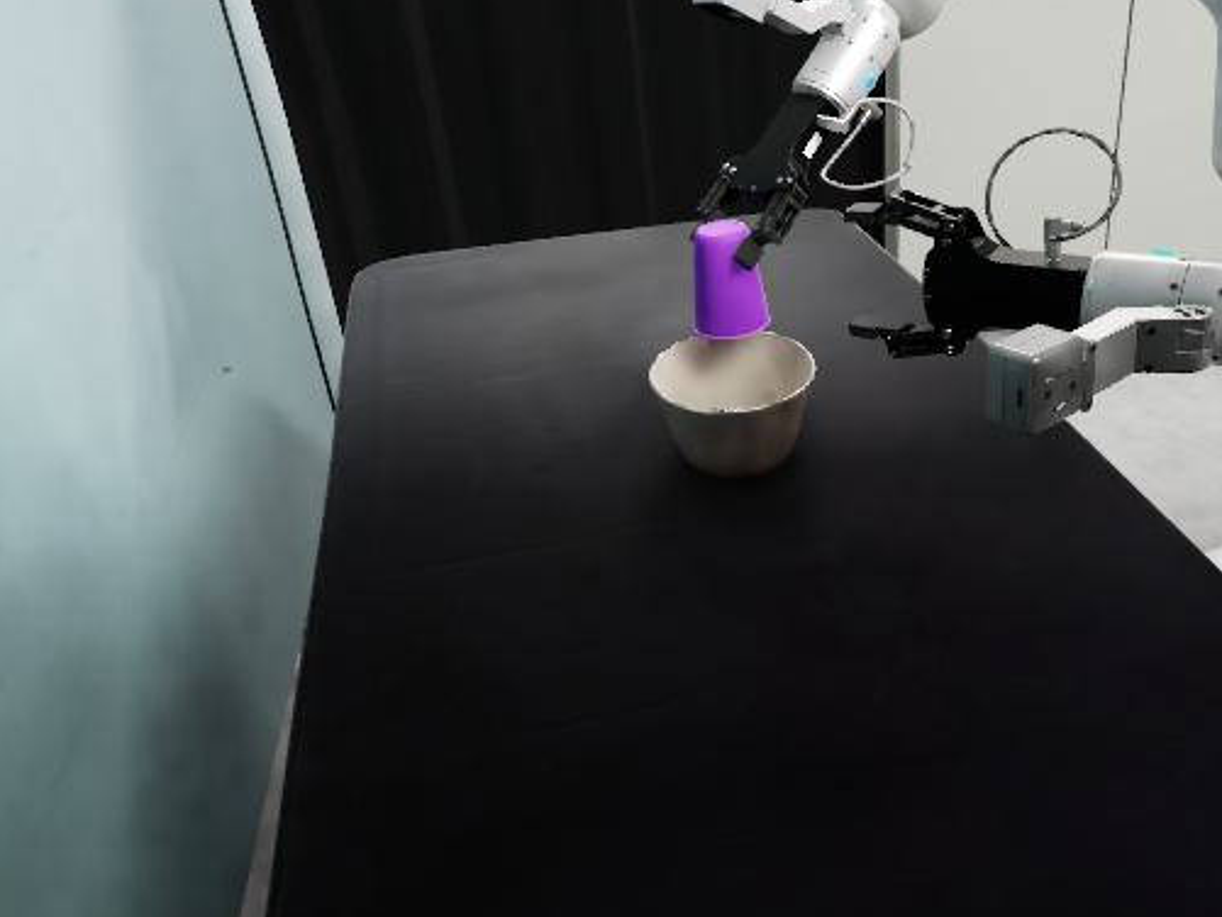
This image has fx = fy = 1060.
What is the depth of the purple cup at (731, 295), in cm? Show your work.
True size ≈ 9.6 cm
Opposite edges: (731, 219), (731, 338)
Size in the image = 338 − 219 = 119 px
Depth = focal length × true size ÷ size in the image = 1060 × 9.6 ÷ 119 = 85.5 cm
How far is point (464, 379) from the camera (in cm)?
102.4
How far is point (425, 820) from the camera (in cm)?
58.4
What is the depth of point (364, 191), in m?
2.23
